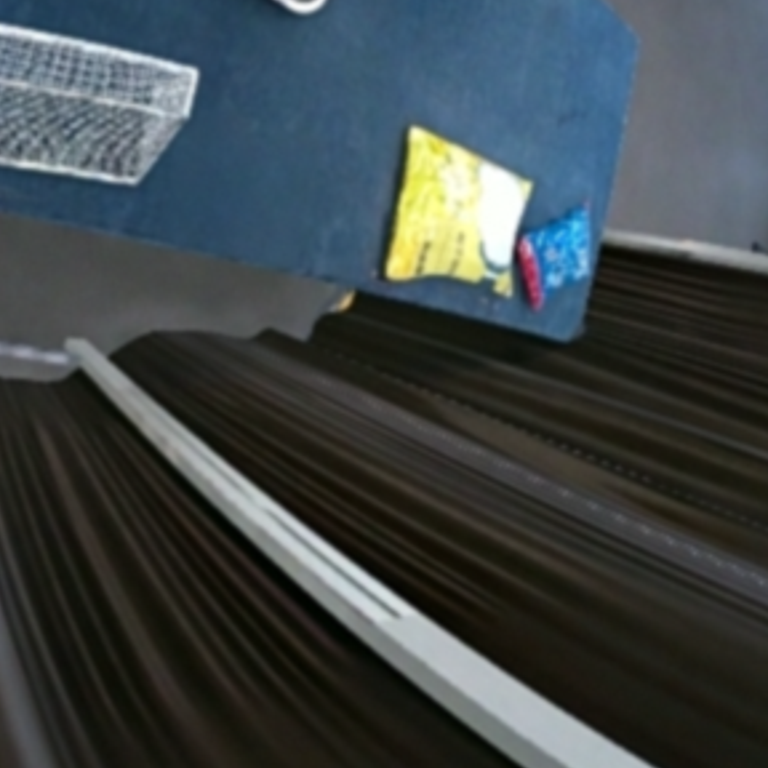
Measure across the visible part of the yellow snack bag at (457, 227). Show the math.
Actual size ≈ 15.9 cm
Endpoints: (450, 274), (471, 152)
Size in the image = sqrt((471 - 450)^2 + (274 - 152)^2) = 124 px
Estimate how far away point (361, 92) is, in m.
0.682
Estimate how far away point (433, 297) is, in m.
0.831
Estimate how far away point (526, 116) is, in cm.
86.5
